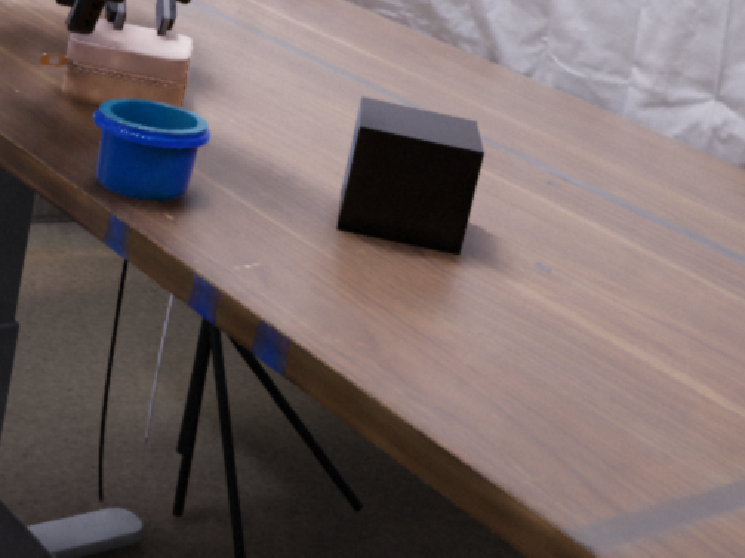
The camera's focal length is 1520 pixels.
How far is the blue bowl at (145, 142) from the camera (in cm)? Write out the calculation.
Real size ≈ 6.7 cm
Edges: (99, 150), (198, 150)
Size in the image = 198 - 99 = 99 px
Distance = focal length · real size / size in the image = 1520 · 6.7 / 99 = 102.9 cm
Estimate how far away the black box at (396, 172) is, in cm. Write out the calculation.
Real size ≈ 8.9 cm
Edges: (347, 162), (475, 190)
Size in the image = √((475 - 347)² + (190 - 162)²) = 131 px
Distance = focal length · real size / size in the image = 1520 · 8.9 / 131 = 103.3 cm
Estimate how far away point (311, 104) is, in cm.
138.4
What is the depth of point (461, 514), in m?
2.53
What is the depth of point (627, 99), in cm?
161.0
